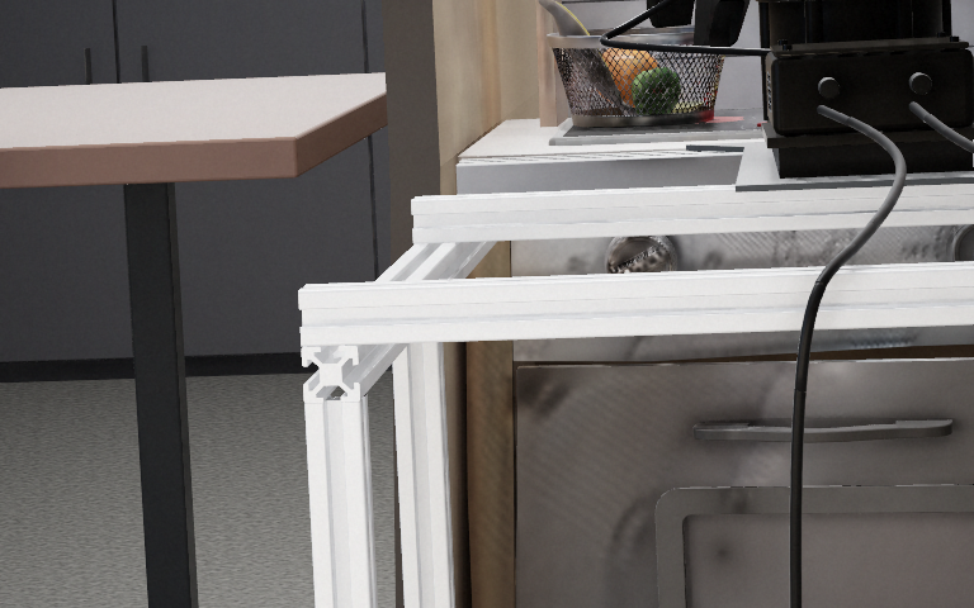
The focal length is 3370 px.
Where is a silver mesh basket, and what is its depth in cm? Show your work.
Pixel: (587, 117)
Opposite edges: (562, 77), (720, 77)
Size in the image = 720 − 562 = 158 px
Real size ≈ 9.6 cm
Distance = focal length × real size / size in the image = 3370 × 9.6 / 158 = 204.8 cm
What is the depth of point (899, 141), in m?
1.492
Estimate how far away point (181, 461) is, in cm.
275.8
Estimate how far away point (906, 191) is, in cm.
149.7
